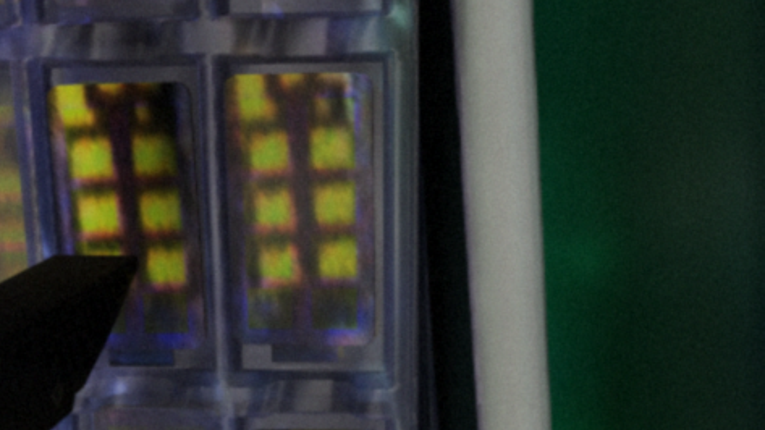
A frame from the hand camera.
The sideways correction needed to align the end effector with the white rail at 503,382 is 6 in to the right.
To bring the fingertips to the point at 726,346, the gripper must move 11 in to the right, 5 in down and 5 in forward.
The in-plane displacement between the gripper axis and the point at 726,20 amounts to 10 in to the right and 2 in up.
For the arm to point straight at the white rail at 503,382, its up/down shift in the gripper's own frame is 6 in down.
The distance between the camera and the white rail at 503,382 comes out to 13 in.
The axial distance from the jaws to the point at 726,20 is 5 in.
